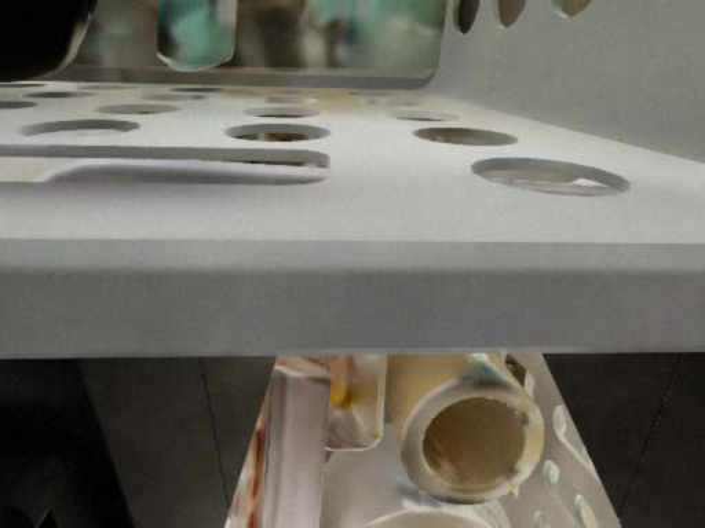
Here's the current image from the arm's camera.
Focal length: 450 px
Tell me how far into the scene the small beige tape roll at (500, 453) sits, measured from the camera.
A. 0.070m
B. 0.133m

B.

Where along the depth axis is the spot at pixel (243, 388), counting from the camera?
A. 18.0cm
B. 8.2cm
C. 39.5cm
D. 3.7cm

B.

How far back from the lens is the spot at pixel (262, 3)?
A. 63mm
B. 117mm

B.

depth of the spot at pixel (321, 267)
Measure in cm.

2.6cm

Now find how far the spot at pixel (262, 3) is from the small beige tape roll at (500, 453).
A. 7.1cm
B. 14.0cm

B.

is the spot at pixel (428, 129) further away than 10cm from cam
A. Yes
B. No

B.

